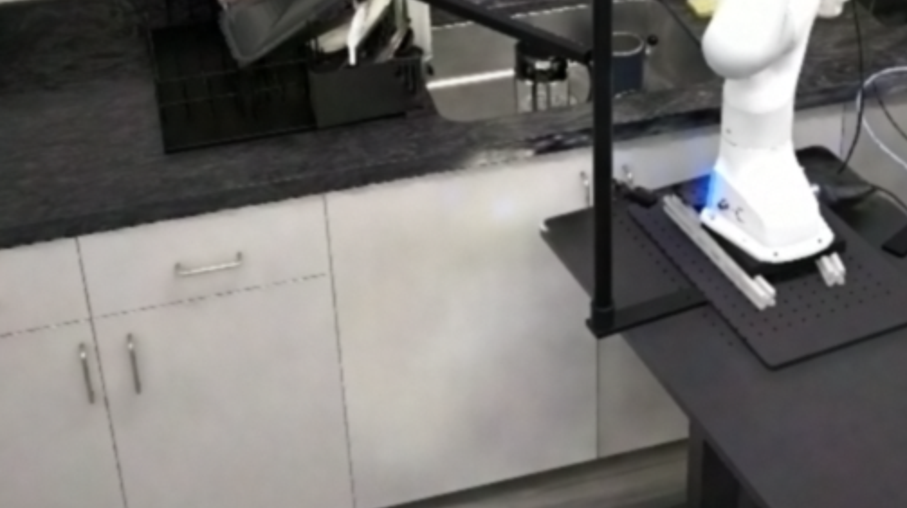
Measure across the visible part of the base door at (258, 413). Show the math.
Real span ≈ 39.5 cm
Endpoints: (113, 441), (342, 398)
Span in the image = sqrt((342 - 113)^2 + (441 - 398)^2) = 233 px
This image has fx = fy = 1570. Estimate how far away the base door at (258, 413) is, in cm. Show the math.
Distance from the camera = focal length * real span / span in the image = 1570 * 39.5 / 233 = 266.2 cm
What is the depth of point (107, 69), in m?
2.907
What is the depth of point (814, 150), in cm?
279.0
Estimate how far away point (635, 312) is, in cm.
236.5
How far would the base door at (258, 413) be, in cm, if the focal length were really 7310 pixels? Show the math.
Distance from the camera = focal length * real span / span in the image = 7310 * 39.5 / 233 = 1239.2 cm
